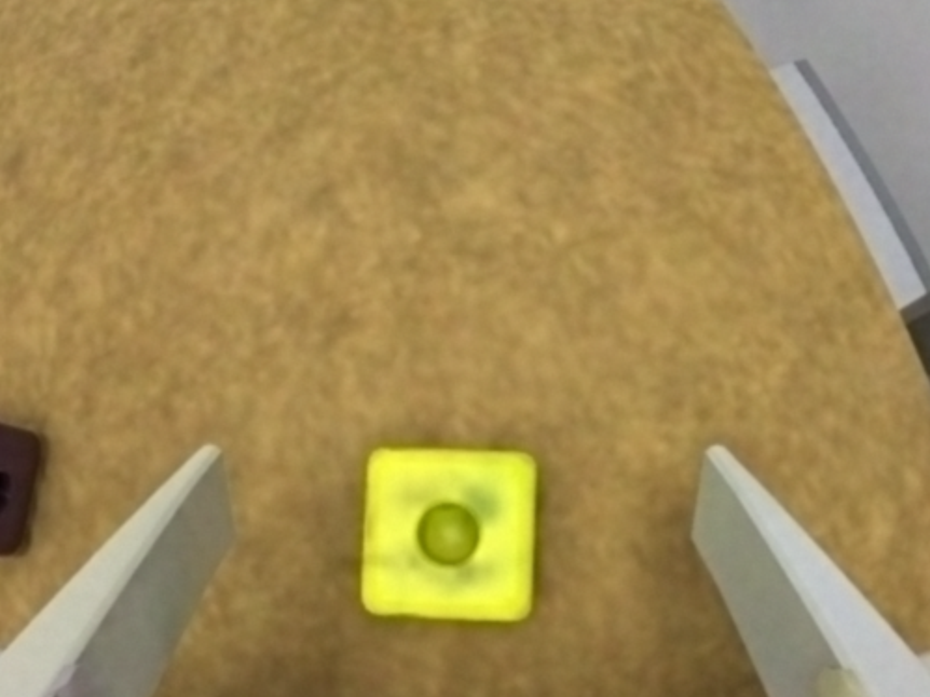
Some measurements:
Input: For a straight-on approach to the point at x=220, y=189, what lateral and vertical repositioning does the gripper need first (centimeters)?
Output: Left 6.9 cm and up 4.2 cm
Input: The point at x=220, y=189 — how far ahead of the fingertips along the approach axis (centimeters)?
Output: 9.2 cm
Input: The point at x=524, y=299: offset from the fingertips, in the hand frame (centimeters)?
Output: Right 1.4 cm, up 1.4 cm and forward 7.3 cm
